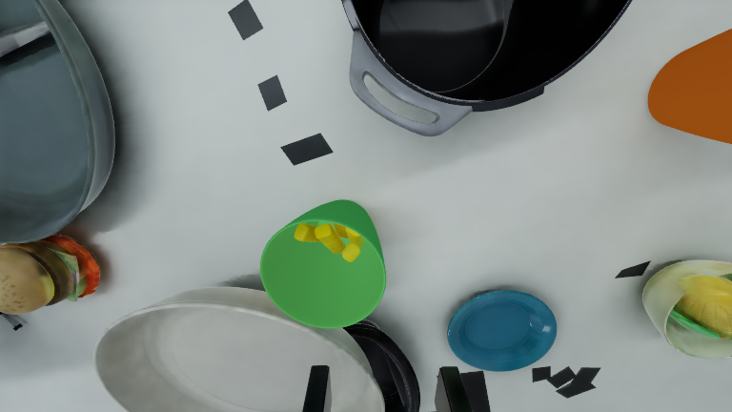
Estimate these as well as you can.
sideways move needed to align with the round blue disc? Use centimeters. right: 13 cm
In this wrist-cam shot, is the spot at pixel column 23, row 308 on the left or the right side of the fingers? left
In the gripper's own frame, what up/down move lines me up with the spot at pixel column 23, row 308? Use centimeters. down: 7 cm
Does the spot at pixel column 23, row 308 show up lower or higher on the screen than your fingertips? higher
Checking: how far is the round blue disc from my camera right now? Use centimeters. 24 cm
